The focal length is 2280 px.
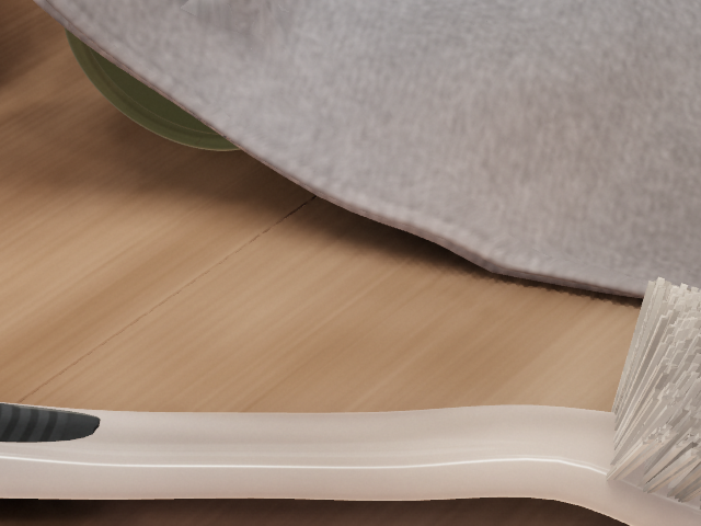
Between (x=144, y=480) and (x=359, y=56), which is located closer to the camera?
(x=144, y=480)

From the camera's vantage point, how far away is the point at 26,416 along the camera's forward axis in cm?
40.6

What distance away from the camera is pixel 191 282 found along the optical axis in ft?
1.533

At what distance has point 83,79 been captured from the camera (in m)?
0.530

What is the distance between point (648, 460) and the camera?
38.1cm

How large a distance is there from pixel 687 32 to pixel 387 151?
72 millimetres

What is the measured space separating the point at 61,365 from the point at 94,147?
76 mm

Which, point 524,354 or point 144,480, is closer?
point 144,480

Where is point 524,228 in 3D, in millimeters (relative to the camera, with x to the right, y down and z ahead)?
(35, -7, 464)

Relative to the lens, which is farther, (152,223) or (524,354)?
(152,223)

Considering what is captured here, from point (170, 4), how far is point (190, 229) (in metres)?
0.049

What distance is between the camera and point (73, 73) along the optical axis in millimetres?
531

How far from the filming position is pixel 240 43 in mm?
468

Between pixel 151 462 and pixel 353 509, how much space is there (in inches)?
1.57

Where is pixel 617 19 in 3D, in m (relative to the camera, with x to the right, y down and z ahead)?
(0.056, -0.051, 0.476)

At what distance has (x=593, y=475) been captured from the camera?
383 millimetres

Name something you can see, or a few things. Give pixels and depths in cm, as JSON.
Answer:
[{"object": "scrub brush", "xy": [606, 462], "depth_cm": 38.4}]

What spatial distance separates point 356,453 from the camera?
15.49 inches
